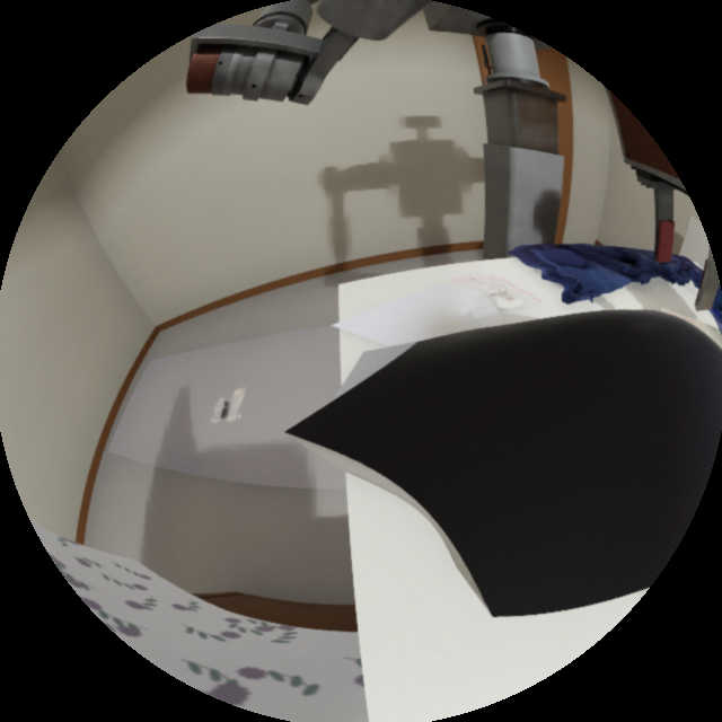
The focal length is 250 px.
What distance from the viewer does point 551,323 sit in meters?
0.09

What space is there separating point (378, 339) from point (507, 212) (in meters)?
0.45

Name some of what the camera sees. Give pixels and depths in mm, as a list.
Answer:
- navy blue cloth [605,273]: 201 mm
- black garment [534,491]: 47 mm

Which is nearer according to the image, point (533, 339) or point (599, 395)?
point (599, 395)

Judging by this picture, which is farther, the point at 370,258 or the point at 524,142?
the point at 370,258

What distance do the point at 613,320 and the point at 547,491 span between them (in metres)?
0.08

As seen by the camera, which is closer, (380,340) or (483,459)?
(483,459)

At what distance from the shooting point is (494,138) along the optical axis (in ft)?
1.08

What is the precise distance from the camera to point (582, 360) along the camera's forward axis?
6.4cm

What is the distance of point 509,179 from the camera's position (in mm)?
346

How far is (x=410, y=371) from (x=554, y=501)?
0.07m

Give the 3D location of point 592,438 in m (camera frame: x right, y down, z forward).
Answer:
(0.065, 0.022, 0.047)

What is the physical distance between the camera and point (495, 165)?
14.45 inches

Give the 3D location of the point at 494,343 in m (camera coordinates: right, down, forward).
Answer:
(0.056, -0.007, 0.097)

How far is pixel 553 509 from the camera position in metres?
0.04

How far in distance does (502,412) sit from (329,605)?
90.1 centimetres

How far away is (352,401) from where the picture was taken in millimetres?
105

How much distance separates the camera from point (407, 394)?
0.09 m
